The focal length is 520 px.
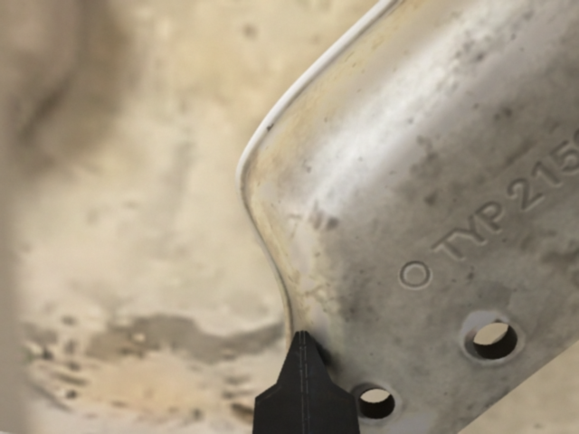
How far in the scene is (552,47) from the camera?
11.4cm

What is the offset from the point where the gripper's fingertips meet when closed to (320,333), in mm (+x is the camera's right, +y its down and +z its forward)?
(5, -2, -14)

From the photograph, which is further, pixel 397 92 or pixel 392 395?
pixel 392 395

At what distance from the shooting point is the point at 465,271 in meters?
0.13

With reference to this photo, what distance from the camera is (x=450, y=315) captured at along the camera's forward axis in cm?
13.6

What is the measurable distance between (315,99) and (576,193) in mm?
68

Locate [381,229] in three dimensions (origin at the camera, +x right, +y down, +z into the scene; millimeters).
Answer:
(23, 3, 130)

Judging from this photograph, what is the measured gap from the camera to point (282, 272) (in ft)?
0.51

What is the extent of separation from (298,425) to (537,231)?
0.240 ft

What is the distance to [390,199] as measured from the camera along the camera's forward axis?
0.13 meters

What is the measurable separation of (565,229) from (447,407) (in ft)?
0.19

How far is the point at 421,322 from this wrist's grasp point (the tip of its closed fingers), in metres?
0.04

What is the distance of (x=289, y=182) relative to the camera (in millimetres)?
136

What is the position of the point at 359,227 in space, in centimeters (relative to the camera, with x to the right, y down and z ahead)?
(1.8, 0.3, 13.0)

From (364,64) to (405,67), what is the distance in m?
0.01

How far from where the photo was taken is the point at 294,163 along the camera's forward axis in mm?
136

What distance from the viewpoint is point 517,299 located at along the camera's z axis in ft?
0.44

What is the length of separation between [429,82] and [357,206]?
3.3 cm

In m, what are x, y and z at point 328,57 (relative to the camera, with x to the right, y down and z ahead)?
(0.011, -0.045, 0.148)

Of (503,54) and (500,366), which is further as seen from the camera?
(500,366)

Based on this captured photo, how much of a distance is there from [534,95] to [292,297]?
85 mm

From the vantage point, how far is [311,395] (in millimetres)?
124

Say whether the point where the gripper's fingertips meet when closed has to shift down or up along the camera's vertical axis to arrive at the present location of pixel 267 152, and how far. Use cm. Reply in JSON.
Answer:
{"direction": "up", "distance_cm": 5.3}
